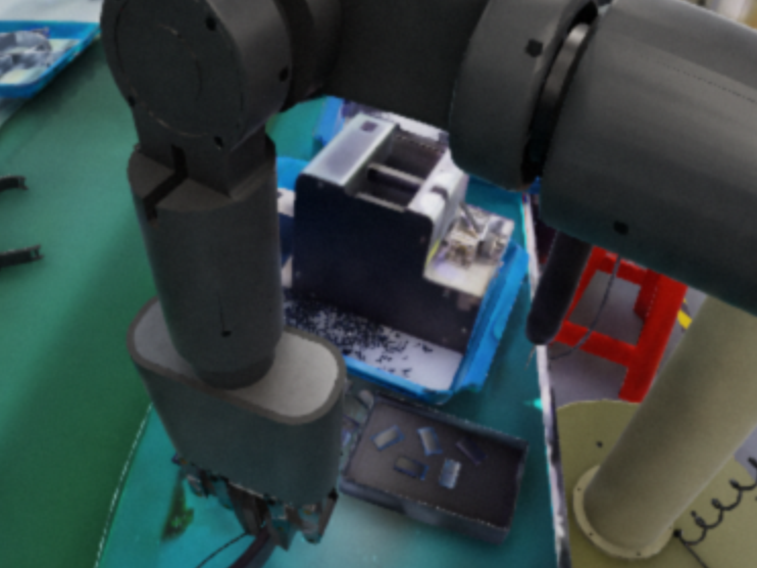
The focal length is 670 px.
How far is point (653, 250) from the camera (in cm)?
14.7
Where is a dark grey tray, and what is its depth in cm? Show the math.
Position in the image: (366, 477)
Endpoints: (355, 441), (518, 495)
Size in the image = √((518 - 355)² + (495 - 441)²) = 172 px
Real size ≈ 15.0 cm
Depth = focal length · real size / size in the image = 670 · 15.0 / 172 = 58.4 cm
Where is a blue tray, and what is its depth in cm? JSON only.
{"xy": [423, 379], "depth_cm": 65.0}
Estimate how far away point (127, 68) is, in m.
0.16
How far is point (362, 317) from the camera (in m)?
0.69
